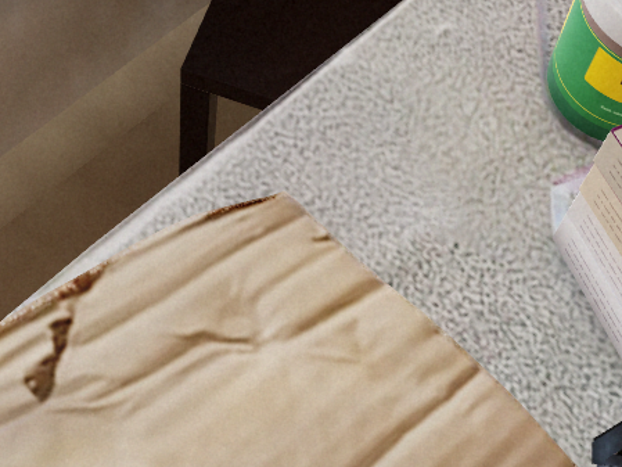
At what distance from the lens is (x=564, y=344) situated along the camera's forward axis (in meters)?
0.580

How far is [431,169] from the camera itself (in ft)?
2.012

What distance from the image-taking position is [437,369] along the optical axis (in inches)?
14.17

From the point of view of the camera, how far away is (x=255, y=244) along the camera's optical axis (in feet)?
1.209

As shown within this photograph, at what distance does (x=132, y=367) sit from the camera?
1.070ft

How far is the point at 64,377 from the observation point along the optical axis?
317 millimetres

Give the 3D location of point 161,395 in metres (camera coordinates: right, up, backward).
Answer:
(-0.038, -0.041, -0.325)

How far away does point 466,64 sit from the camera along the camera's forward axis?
0.642 m

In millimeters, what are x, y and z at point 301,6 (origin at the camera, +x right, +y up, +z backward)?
(-11, 255, -1431)

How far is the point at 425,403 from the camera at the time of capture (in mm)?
351

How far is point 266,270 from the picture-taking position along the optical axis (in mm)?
364

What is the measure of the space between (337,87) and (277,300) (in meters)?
0.285

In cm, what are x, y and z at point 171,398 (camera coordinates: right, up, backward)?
(-3.5, -4.2, -32.5)
